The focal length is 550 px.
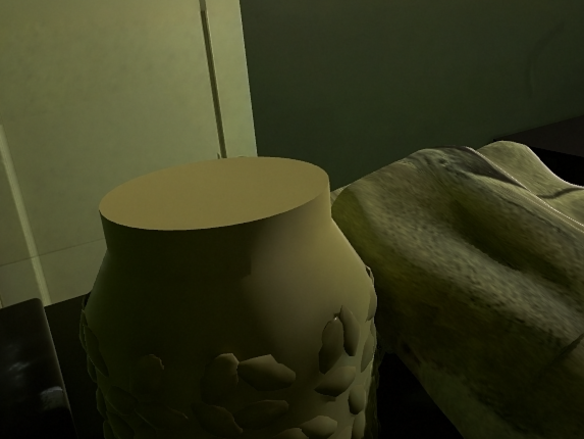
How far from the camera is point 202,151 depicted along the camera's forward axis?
161.4 centimetres

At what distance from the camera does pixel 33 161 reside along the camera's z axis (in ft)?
4.647

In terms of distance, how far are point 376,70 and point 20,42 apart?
1247 millimetres

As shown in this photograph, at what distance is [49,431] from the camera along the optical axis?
0.962 feet

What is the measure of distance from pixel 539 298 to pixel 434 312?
0.145ft

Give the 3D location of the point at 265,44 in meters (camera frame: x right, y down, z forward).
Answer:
(-0.089, -0.580, 1.810)

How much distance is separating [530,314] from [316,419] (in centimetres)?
10.2

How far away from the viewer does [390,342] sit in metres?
0.289

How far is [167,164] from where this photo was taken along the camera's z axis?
157.4cm

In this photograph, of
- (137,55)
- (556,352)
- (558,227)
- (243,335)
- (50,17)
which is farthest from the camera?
(137,55)

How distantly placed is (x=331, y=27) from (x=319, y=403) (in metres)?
1.863

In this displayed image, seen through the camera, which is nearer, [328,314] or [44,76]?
[328,314]

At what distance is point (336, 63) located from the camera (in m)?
1.972

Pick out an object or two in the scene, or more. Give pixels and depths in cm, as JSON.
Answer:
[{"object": "black rectangular box", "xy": [39, 415], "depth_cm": 29.4}]

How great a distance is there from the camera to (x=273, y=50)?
1831 mm

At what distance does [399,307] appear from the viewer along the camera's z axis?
0.270 meters

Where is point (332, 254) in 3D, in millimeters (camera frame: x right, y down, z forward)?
(17, 14, 228)

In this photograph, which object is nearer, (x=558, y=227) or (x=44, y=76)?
(x=558, y=227)
